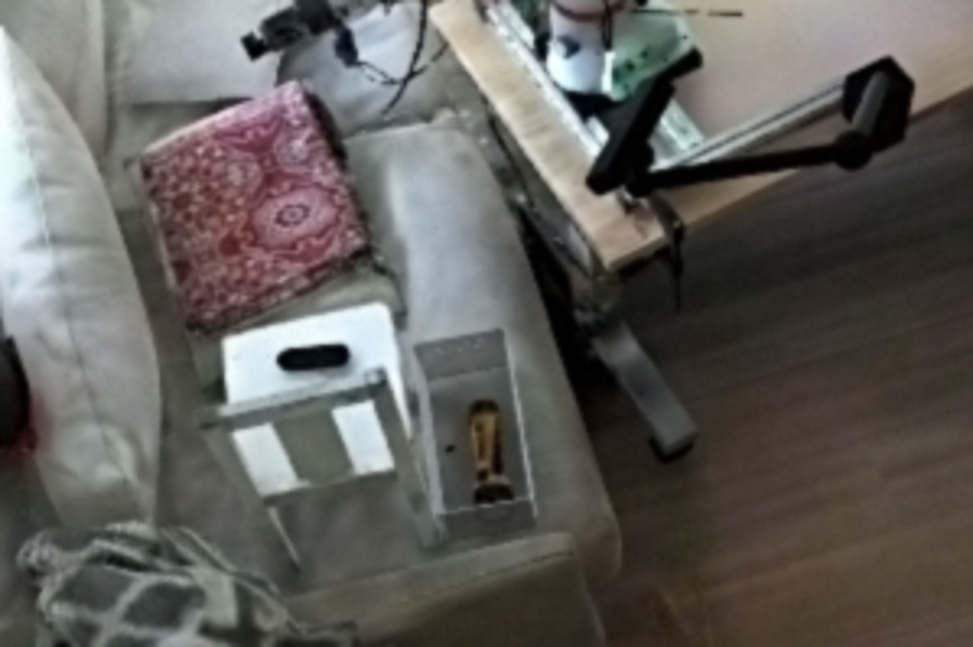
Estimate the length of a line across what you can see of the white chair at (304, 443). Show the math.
True span ~ 27.4 cm
Edge pixels: (218, 461), (409, 422)
Span in the image = sqrt((409 - 218)**2 + (461 - 422)**2) = 195 px
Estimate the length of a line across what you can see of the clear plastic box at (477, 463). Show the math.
True span ~ 33.0 cm
Edge pixels: (457, 335), (489, 536)
Span in the image = sqrt((489 - 457)**2 + (536 - 335)**2) = 204 px
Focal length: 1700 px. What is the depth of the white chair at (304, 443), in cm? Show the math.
Depth = focal length * true span / span in the image = 1700 * 27.4 / 195 = 238.9 cm
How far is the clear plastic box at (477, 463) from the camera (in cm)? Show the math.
Depth = focal length * true span / span in the image = 1700 * 33.0 / 204 = 275.0 cm
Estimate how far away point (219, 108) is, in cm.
328.5
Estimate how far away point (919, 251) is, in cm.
334.0
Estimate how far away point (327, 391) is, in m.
2.28
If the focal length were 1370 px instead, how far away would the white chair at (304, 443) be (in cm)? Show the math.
Depth = focal length * true span / span in the image = 1370 * 27.4 / 195 = 192.5 cm
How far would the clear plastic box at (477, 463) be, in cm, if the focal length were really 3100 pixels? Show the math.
Depth = focal length * true span / span in the image = 3100 * 33.0 / 204 = 501.5 cm
